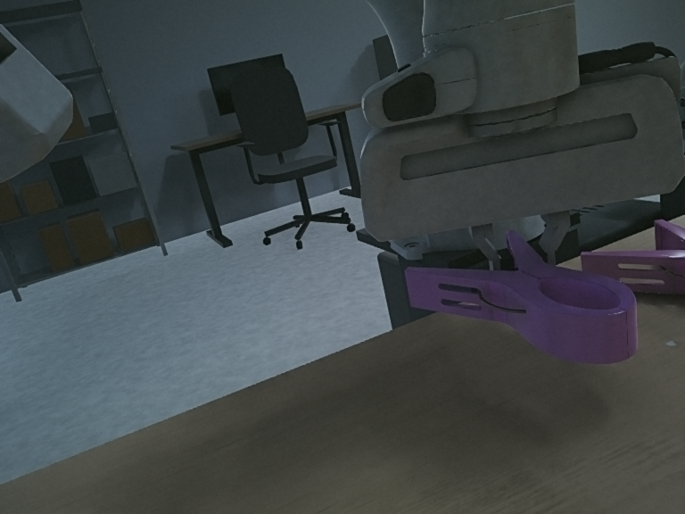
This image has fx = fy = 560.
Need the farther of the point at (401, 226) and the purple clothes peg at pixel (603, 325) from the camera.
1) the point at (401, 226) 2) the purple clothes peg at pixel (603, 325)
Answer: 1) the point at (401, 226)
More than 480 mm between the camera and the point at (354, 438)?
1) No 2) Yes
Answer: 1) No
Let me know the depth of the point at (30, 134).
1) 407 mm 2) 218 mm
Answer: 2) 218 mm
